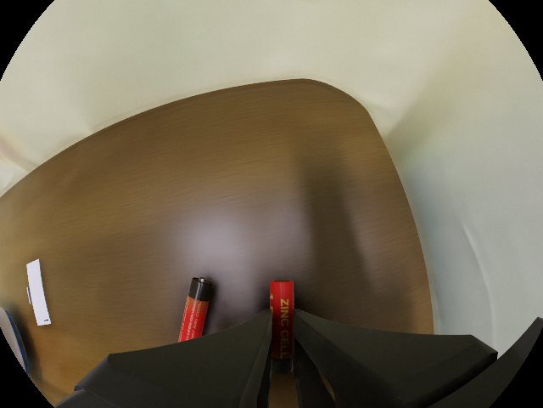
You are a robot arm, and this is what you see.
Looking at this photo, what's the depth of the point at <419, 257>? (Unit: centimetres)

9.4 centimetres

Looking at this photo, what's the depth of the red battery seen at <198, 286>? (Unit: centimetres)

8.0 centimetres

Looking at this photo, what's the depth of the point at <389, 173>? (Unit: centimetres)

10.9 centimetres

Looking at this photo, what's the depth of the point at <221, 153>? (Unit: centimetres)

11.0 centimetres

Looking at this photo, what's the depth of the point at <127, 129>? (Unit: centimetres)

11.6 centimetres

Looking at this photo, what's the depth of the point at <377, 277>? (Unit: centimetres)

9.2 centimetres

